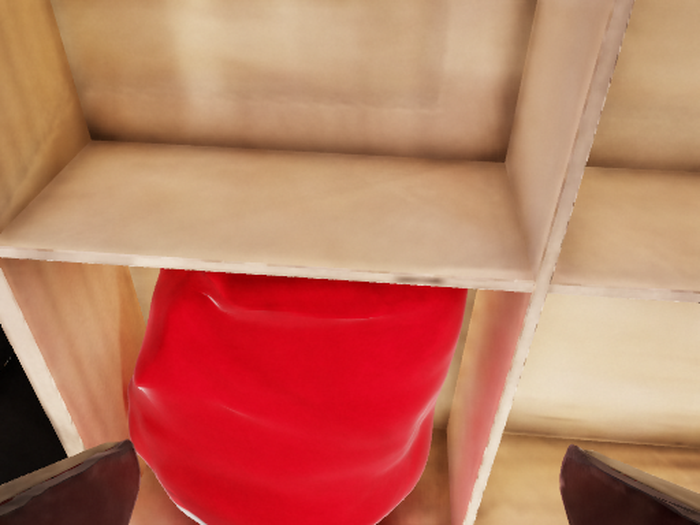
Prompt: I'd like the distance from the camera to point [119, 74]. [cm]
Response: 13.7 cm.

Prompt: Depth estimate for point [692, 431], please. [cm]
Response: 20.0 cm.

Prompt: Depth reading at point [401, 245] (cm)?
Response: 11.4 cm.

Prompt: how far away is point [138, 328] from the camera in this shot
[cm]
Response: 18.4 cm.

